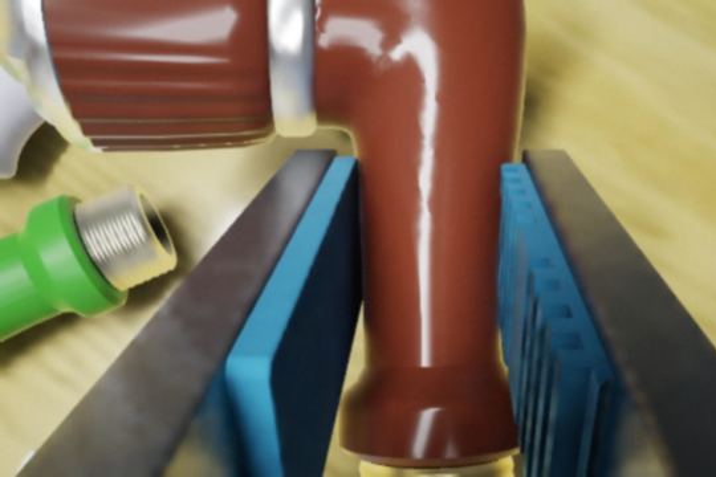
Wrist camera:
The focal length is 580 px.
| depth reading for the green faucet located at 60,264 | 11.2 centimetres |
| the green faucet located at 60,264 up/down offset (gripper frame) | down 1.8 centimetres |
| lateral gap from the fingertips to the green faucet located at 60,264 | left 7.1 centimetres |
